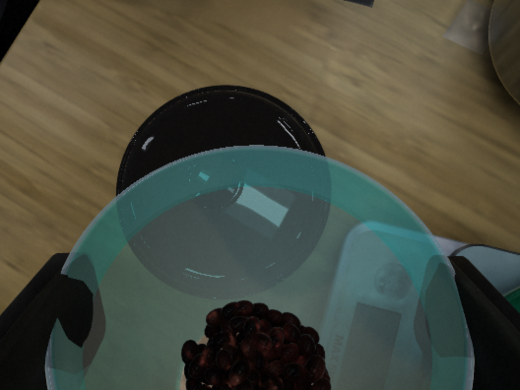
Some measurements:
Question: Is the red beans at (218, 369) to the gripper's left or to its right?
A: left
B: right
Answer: A

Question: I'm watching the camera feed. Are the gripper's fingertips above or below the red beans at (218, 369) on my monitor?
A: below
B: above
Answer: B

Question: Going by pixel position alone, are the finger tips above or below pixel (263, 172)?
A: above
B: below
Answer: B

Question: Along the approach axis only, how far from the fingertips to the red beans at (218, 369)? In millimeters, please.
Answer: 18 millimetres

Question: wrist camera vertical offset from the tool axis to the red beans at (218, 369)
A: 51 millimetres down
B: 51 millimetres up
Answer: A

